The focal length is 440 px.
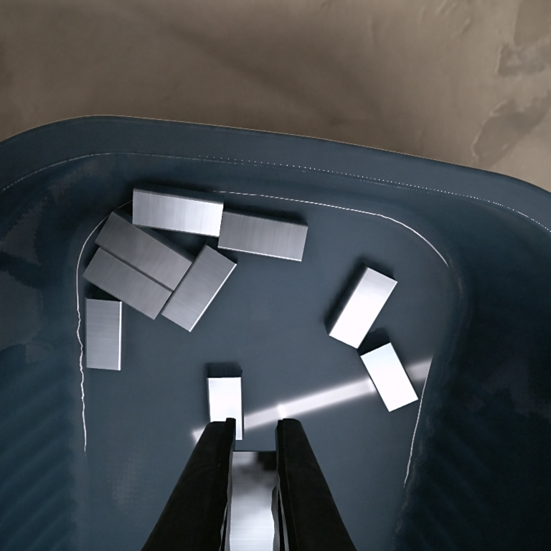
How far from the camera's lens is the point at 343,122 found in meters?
0.144

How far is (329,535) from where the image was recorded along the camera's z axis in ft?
0.208

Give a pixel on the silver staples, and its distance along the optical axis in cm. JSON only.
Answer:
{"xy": [143, 247], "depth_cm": 14.5}

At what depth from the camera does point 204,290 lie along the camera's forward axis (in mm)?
150

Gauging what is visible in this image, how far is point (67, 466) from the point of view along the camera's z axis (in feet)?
0.569

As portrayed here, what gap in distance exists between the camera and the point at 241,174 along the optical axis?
138 mm

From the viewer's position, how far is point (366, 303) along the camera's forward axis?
153mm

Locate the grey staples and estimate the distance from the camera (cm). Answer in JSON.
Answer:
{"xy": [161, 215], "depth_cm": 14.0}

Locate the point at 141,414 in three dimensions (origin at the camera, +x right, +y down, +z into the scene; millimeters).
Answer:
(-52, 54, 171)

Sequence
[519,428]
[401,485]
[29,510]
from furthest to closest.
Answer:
[401,485] → [29,510] → [519,428]

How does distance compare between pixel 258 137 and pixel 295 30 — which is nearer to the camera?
pixel 258 137

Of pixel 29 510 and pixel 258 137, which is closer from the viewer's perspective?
pixel 258 137

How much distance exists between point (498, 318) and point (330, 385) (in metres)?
0.064

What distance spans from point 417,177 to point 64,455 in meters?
0.165

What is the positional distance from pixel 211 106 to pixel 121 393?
0.361 feet

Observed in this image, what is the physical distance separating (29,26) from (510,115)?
0.507 feet

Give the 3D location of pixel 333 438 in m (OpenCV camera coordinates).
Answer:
(0.023, 0.065, 0.175)

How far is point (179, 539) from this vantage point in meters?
0.062

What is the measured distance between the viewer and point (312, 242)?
0.501 feet
